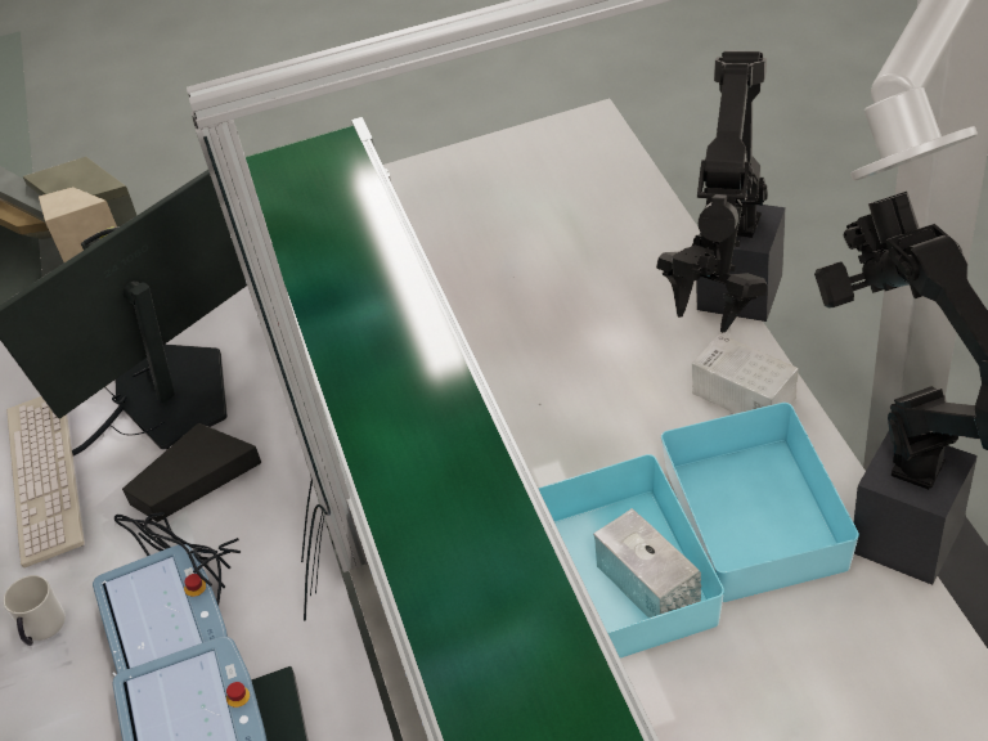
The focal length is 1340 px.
closer to camera (the keyboard vs the grey box at (x=631, y=543)):
the grey box
the mug depth (from camera):
239 cm
the mug size along longest axis:
12 cm
the white box at (x=766, y=378) camera range:
242 cm
